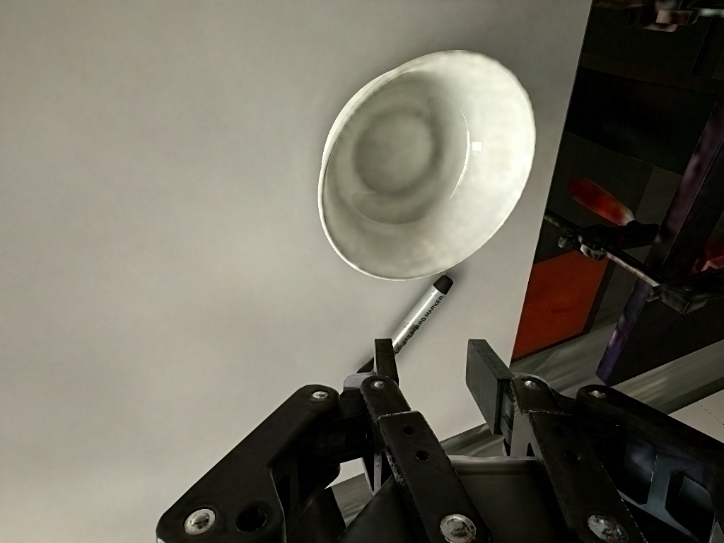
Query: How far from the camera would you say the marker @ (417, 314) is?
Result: About 34.2 cm
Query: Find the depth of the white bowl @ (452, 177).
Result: About 25.7 cm
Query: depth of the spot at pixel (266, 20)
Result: About 19.3 cm
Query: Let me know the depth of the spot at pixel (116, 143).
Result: About 20.2 cm
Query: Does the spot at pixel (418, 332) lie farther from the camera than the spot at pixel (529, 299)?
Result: Nope
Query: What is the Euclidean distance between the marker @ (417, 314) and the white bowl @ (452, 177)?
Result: About 13.3 cm
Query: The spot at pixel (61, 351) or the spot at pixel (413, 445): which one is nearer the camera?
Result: The spot at pixel (413, 445)
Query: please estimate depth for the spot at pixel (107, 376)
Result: About 28.6 cm
